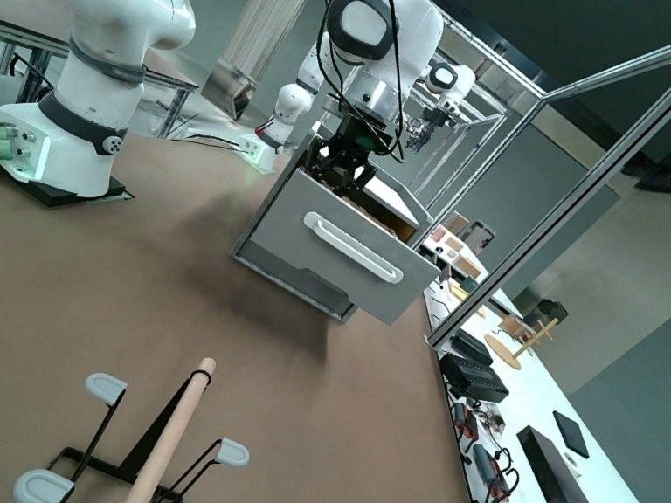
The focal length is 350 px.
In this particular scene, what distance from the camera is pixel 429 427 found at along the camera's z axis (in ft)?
2.594

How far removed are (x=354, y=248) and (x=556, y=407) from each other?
153.6 centimetres

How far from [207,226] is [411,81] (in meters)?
0.592

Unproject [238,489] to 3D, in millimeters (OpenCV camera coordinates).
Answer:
(-119, 294, 428)

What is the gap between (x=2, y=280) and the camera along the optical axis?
452 millimetres

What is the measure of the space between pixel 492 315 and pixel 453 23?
1.764m

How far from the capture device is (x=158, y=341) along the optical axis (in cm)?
52.7

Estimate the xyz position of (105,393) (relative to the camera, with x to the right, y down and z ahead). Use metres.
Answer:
(-0.171, 0.105, 0.258)

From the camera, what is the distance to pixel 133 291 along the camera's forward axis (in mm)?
573

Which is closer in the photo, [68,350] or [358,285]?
[68,350]

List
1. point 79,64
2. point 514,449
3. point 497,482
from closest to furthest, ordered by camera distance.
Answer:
1. point 79,64
2. point 497,482
3. point 514,449

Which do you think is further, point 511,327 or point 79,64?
point 511,327

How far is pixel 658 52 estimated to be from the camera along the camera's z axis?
1.102m

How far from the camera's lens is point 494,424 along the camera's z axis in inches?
40.39

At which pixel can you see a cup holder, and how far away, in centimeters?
[157,436], 33.6 centimeters

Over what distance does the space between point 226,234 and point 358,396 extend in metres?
0.521

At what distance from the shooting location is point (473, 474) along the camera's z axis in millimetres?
775

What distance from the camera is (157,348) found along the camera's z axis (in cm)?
51.5

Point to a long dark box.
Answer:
(543,455)
